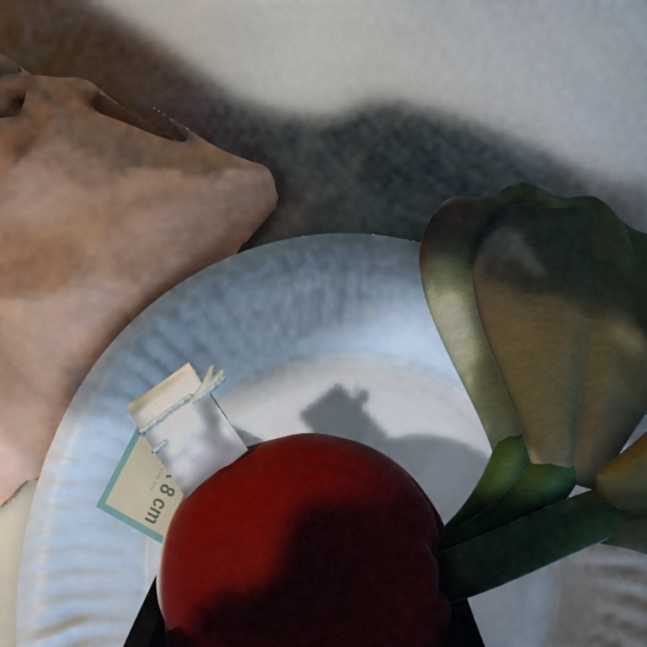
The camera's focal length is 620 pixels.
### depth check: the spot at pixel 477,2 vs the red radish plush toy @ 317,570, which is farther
The spot at pixel 477,2

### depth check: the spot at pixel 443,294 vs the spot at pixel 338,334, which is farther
The spot at pixel 338,334

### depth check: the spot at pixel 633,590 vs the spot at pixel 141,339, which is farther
The spot at pixel 141,339

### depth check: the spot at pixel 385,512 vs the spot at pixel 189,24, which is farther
The spot at pixel 189,24

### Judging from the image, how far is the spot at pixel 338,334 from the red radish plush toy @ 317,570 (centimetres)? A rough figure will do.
13 centimetres

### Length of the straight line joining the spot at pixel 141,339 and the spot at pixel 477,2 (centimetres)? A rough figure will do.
20 centimetres

